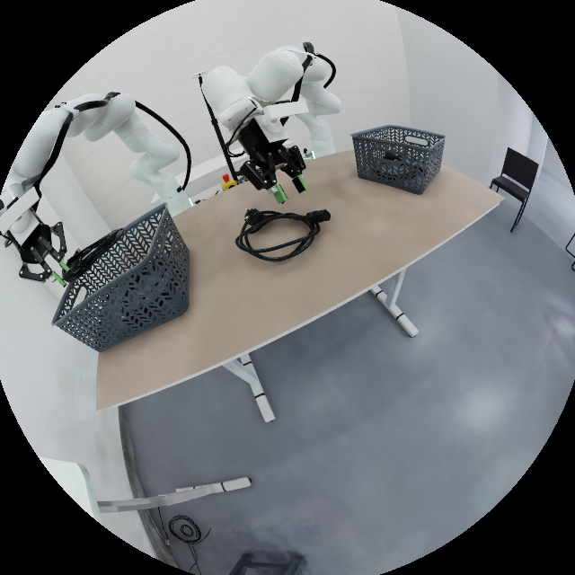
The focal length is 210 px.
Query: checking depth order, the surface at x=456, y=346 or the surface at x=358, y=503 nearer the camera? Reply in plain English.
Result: Comparing the surface at x=456, y=346 and the surface at x=358, y=503, the smaller distance from the camera belongs to the surface at x=358, y=503.
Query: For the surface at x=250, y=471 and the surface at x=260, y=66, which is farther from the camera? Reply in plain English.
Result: Of the two, the surface at x=250, y=471 and the surface at x=260, y=66, the farther is the surface at x=250, y=471.
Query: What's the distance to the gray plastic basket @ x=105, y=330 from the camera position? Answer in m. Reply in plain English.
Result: The depth of the gray plastic basket @ x=105, y=330 is 0.278 meters.
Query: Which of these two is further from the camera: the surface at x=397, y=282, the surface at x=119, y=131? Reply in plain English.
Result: From the camera's viewpoint, the farther of the surface at x=397, y=282 and the surface at x=119, y=131 is the surface at x=397, y=282.
